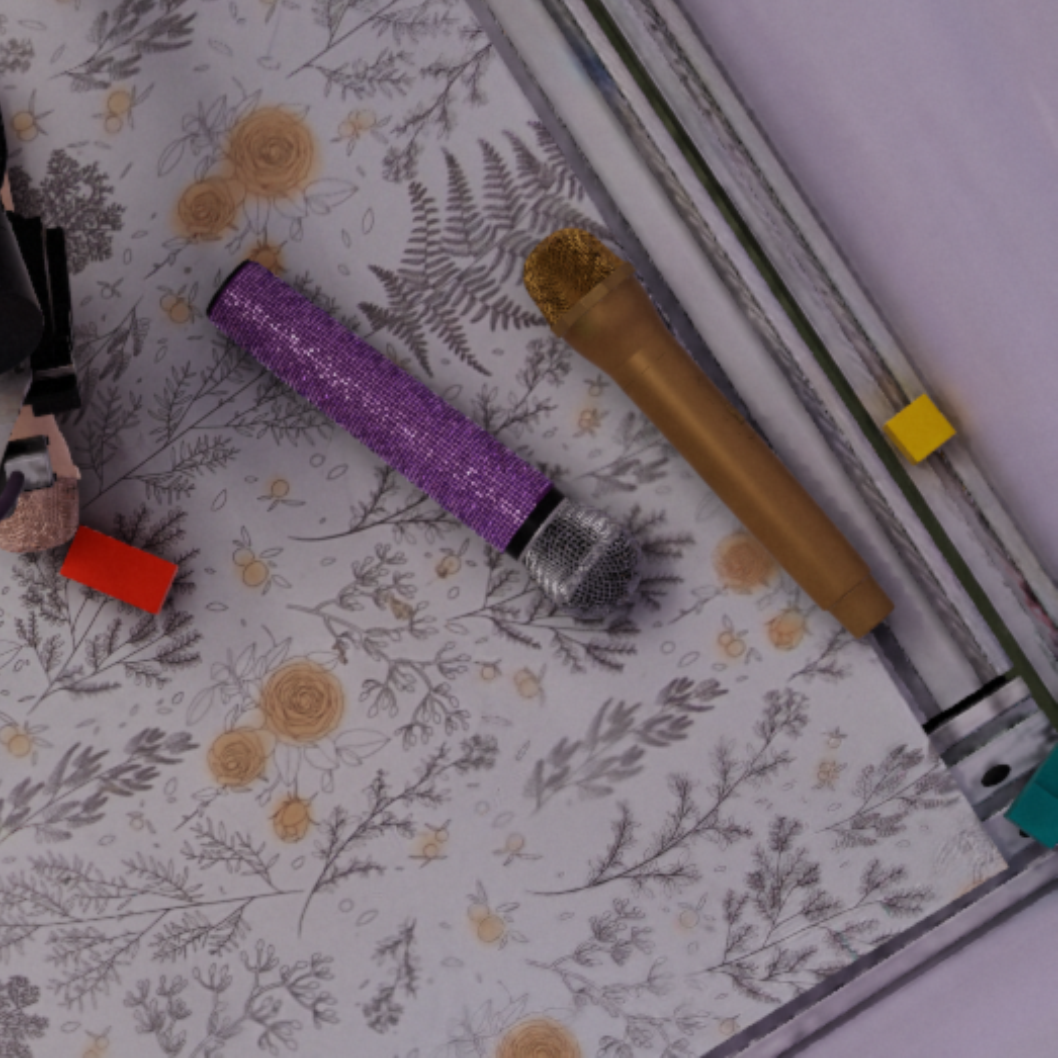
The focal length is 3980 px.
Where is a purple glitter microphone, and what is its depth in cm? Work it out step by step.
Location: (280, 320)
Edges: (232, 271), (629, 597)
Apparent size = √((629 - 232)² + (597 - 271)²) = 514 px
True size ≈ 24.3 cm
Distance from the camera = focal length × true size / apparent size = 3980 × 24.3 / 514 = 188.2 cm
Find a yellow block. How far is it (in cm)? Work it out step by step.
Location: (917, 435)
Edges: (897, 446), (940, 412)
Apparent size = √((940 - 897)² + (446 - 412)²) = 55 px
True size ≈ 2.6 cm
Distance from the camera = focal length × true size / apparent size = 3980 × 2.6 / 55 = 188.1 cm
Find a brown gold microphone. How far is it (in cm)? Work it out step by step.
Location: (664, 387)
Edges: (538, 244), (894, 608)
Apparent size = √((894 - 538)² + (608 - 244)²) = 509 px
True size ≈ 24.0 cm
Distance from the camera = focal length × true size / apparent size = 3980 × 24.0 / 509 = 187.7 cm
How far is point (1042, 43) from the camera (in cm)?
127.3
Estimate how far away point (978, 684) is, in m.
1.906
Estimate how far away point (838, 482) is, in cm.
191.6
